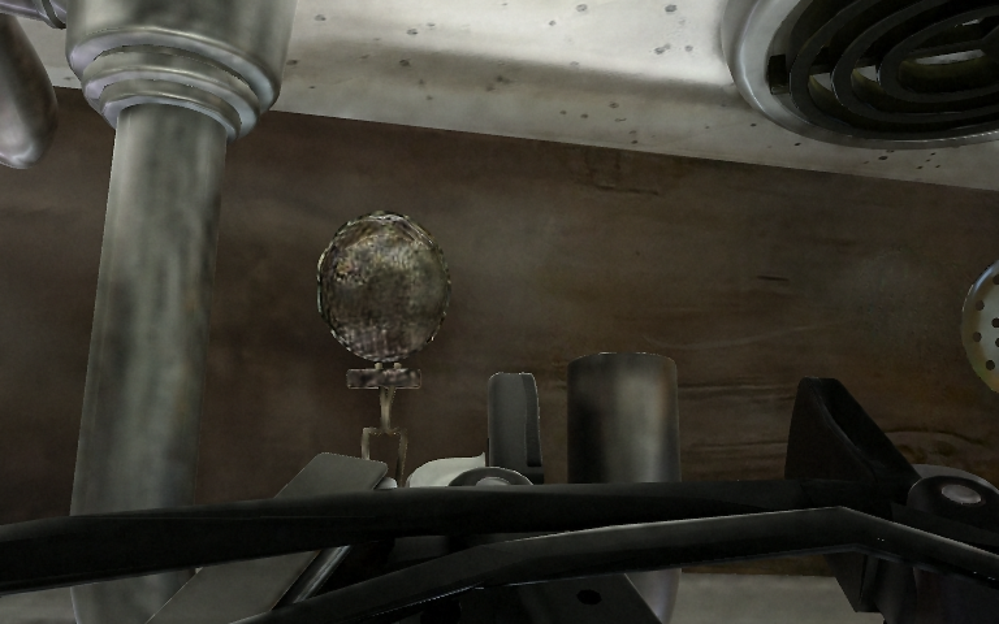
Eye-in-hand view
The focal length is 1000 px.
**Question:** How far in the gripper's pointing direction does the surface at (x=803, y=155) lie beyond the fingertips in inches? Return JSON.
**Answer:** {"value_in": 7.6}

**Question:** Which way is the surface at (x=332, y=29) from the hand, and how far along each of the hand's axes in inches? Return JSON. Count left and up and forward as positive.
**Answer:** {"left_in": 2.9, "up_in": 2.1, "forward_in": 5.5}

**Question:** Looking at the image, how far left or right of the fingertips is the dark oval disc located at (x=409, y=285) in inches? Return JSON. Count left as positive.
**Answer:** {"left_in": 2.0}

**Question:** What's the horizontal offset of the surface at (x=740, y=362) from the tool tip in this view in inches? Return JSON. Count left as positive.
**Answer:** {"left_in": -2.2}

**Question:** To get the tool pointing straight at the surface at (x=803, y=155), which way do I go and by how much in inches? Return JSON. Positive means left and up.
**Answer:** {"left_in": -3.3, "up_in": 0.2}

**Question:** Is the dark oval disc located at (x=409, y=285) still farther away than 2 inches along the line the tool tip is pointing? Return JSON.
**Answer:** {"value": true}

